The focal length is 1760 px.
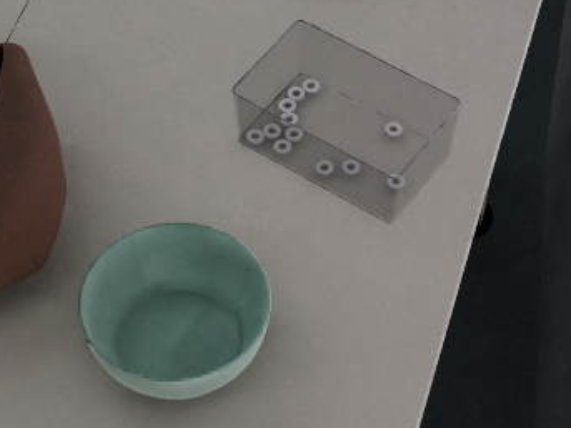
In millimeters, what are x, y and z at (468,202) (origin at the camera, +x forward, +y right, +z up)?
(1310, 135, 9)

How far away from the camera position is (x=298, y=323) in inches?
49.00

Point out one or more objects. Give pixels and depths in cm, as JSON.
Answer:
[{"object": "green bowl", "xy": [163, 343], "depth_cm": 122.9}, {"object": "clear plastic box", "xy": [345, 155], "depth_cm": 126.4}]

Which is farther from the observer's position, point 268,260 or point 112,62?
point 112,62

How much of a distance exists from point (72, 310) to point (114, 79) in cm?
22.0

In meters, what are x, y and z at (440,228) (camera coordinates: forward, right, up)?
(1.295, 0.113, -0.011)

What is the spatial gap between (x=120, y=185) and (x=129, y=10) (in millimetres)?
180

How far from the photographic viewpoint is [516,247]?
7.375ft

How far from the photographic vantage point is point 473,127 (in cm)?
135.4

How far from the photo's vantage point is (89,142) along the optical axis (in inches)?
52.96

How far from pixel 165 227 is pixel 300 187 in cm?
13.8

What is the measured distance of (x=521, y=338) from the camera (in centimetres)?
216.4

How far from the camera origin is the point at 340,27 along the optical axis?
4.649 ft

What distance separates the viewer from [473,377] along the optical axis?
213.1 cm

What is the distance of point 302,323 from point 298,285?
33 mm

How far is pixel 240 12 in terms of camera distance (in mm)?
1427
